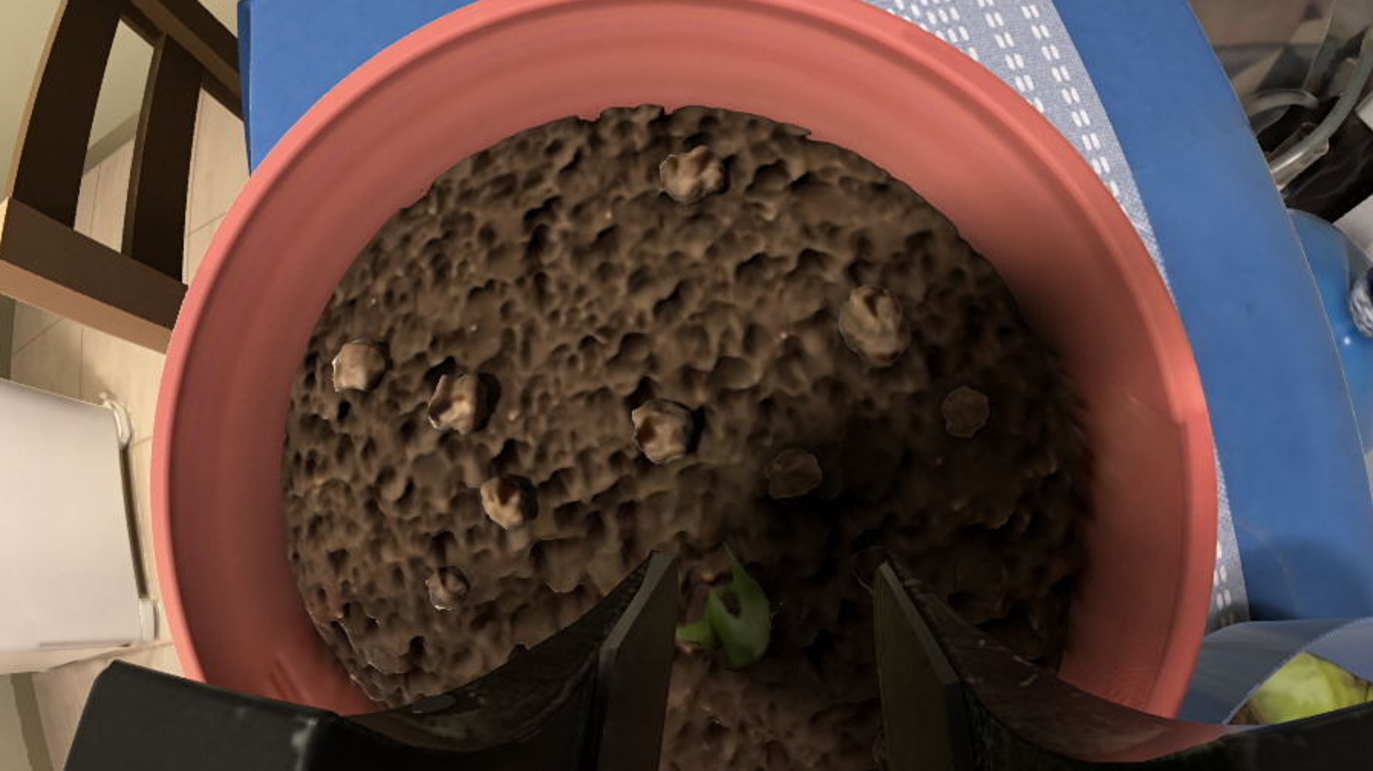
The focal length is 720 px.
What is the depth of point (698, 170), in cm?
20.8
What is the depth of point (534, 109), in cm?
21.8
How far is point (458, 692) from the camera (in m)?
0.07
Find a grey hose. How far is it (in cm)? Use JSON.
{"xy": [1311, 146], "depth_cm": 50.1}
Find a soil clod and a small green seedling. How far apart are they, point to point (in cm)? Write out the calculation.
Soil clod: at (885, 335), depth ≈ 20.4 cm
Small green seedling: at (755, 635), depth ≈ 20.4 cm
Gap in the image plane ≈ 9.5 cm
Depth gap = 20.4 − 20.4 = 0.0 cm
Straight-line distance = √(gap in the image plane² + depth gap²) = √(9.5² + 0.0²) = 9.5 cm
